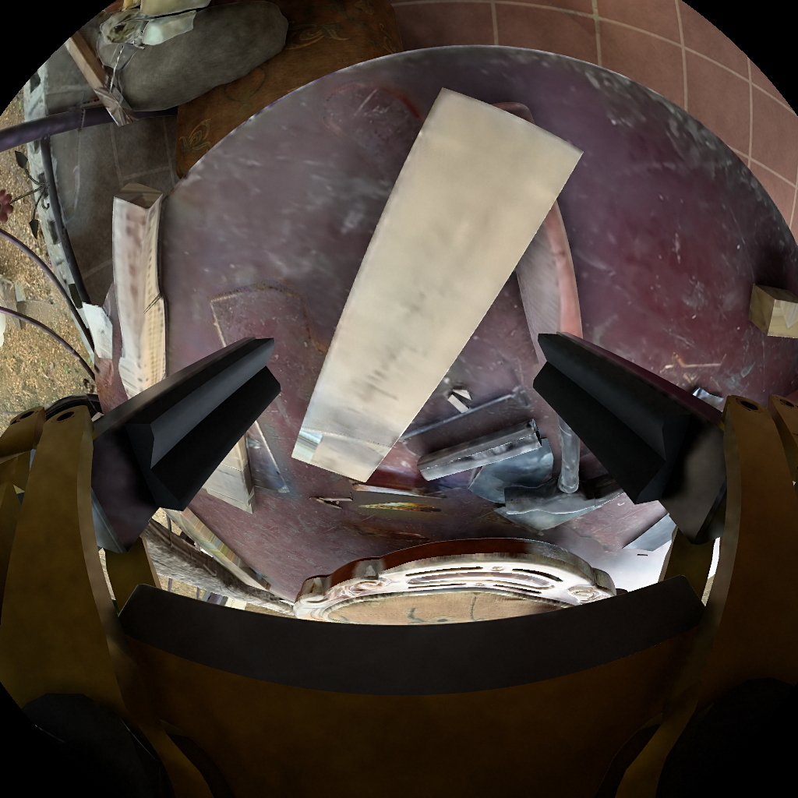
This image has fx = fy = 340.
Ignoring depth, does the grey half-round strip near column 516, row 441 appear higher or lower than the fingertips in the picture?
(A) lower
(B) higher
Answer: A
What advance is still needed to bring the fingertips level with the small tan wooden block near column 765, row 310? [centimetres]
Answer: 2.4 cm.
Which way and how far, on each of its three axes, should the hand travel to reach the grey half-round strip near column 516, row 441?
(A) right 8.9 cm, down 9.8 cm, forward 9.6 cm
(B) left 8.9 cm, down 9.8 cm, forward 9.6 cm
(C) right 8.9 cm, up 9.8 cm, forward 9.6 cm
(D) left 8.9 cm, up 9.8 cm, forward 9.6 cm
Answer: A
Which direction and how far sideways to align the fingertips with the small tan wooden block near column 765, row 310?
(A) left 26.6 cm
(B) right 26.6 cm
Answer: B
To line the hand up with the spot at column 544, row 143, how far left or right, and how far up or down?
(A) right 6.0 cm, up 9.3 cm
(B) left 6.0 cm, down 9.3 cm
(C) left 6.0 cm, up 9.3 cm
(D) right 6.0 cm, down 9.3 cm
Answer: A
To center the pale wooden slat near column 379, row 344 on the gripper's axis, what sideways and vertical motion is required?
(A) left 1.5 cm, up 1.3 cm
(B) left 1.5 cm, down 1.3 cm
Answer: B
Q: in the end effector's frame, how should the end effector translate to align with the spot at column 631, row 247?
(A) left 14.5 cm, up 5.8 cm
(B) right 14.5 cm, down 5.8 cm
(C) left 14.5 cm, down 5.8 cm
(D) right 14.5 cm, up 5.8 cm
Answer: D
